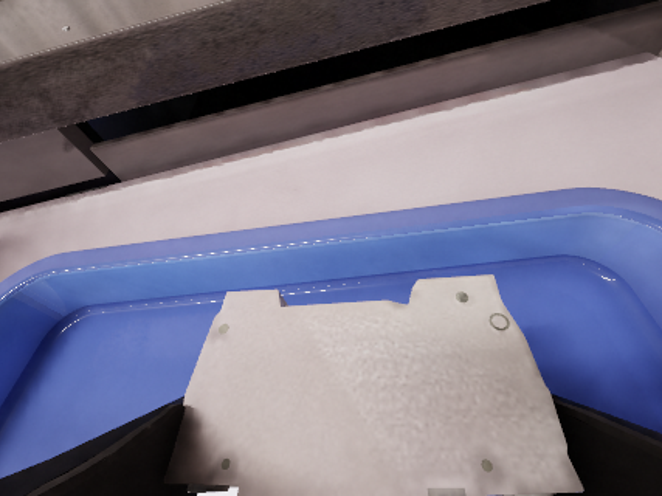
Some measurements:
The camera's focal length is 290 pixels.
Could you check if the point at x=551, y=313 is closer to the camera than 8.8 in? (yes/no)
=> yes
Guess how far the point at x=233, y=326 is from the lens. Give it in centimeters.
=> The depth is 7.5 cm.
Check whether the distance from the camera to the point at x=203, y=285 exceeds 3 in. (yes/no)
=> yes
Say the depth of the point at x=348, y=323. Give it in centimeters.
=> 7.0 cm or so.
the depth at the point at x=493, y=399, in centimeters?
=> Roughly 5.4 cm.
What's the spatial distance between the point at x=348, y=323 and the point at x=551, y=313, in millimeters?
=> About 101 mm apart.
